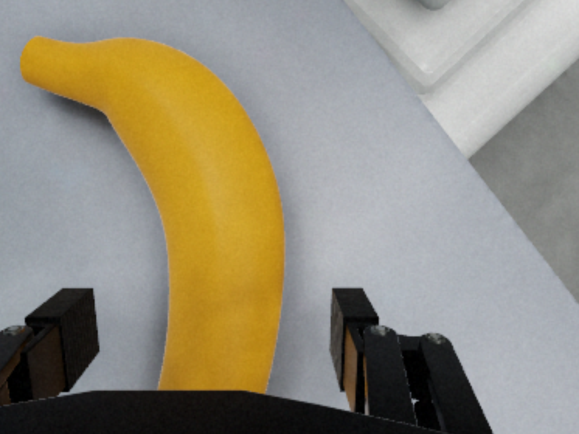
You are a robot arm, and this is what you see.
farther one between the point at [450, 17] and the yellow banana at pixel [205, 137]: the point at [450, 17]
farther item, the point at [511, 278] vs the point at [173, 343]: the point at [511, 278]
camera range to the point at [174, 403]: 6.3 cm
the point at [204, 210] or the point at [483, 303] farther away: the point at [483, 303]
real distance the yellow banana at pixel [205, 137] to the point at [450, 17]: 55.1 cm
